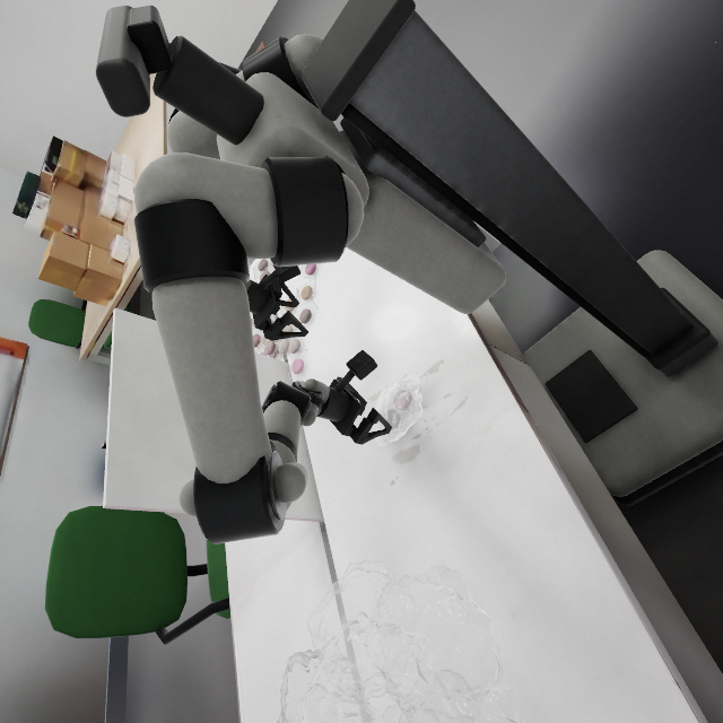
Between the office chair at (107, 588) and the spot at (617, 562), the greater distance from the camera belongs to the office chair at (107, 588).
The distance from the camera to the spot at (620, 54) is six feet.
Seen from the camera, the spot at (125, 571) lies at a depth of five feet.
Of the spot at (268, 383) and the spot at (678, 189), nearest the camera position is the spot at (268, 383).
